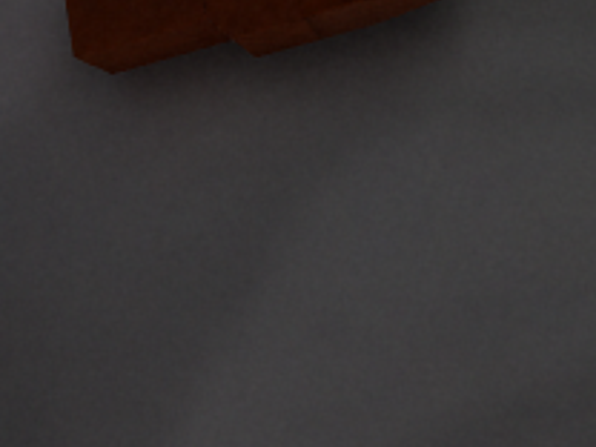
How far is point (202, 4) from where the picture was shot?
122mm

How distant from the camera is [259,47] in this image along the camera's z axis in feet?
0.426

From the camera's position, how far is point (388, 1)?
0.119 metres

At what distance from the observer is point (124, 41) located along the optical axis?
0.126 meters

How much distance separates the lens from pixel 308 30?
0.126m

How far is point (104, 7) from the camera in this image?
127 mm

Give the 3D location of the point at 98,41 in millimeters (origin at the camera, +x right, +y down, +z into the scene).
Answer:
(-38, -35, 127)

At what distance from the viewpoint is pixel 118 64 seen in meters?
0.138

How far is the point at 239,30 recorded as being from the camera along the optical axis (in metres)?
0.121

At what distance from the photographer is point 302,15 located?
0.388ft
